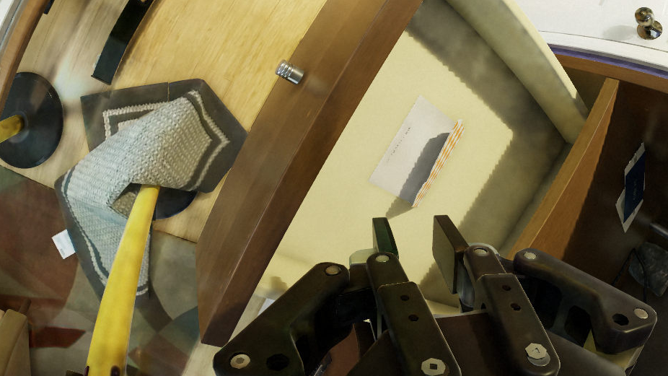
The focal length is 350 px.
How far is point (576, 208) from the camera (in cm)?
29.2
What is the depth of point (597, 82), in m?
0.28
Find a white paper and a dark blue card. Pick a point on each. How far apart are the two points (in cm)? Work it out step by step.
White paper: at (423, 154), depth ~ 33.5 cm
Dark blue card: at (633, 176), depth ~ 31.7 cm
Gap in the image plane ~ 25.6 cm
Depth gap = 33.5 - 31.7 = 1.8 cm
Total distance = sqrt(gap in the image plane**2 + depth gap**2) = sqrt(25.6**2 + 1.8**2) = 25.7 cm
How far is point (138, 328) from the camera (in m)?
1.35
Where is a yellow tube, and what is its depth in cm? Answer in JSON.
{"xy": [101, 372], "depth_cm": 36.1}
